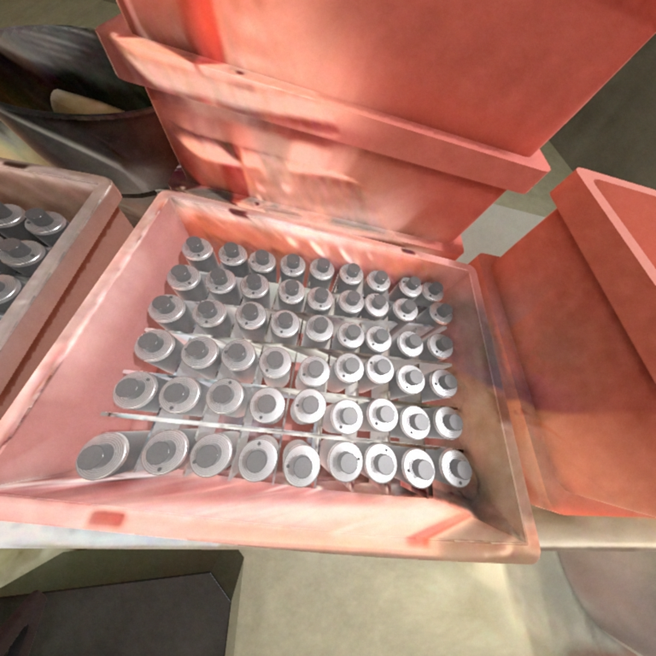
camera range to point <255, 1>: 0.15 metres
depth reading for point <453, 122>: 0.19 metres
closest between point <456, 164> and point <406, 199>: Point <456, 164>
